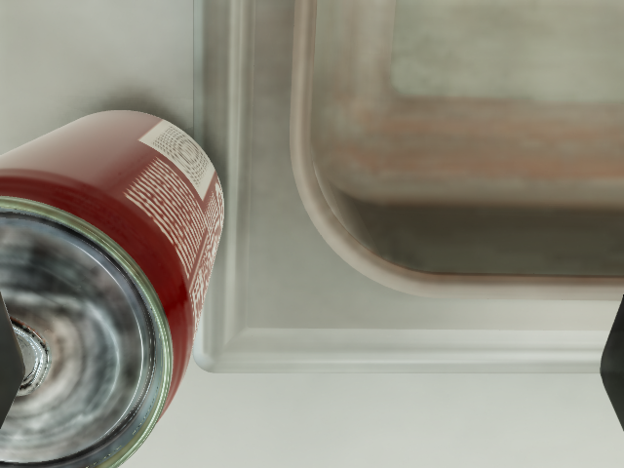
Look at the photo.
Farther one, the spot at pixel (504, 392) or the spot at pixel (608, 83)?
A) the spot at pixel (504, 392) B) the spot at pixel (608, 83)
Answer: B)
For this image, determine the depth of the spot at pixel (255, 452).
A) 24.0 cm B) 15.9 cm
Answer: A)
How far does the spot at pixel (582, 376) lie from the point of view of this shot?
A) 13.8 cm B) 42.8 cm C) 24.3 cm
Answer: C)
Please tell me the depth of the spot at pixel (290, 269) as seen from the camera.
A) 21.9 cm B) 12.2 cm C) 6.7 cm D) 39.4 cm
Answer: A)
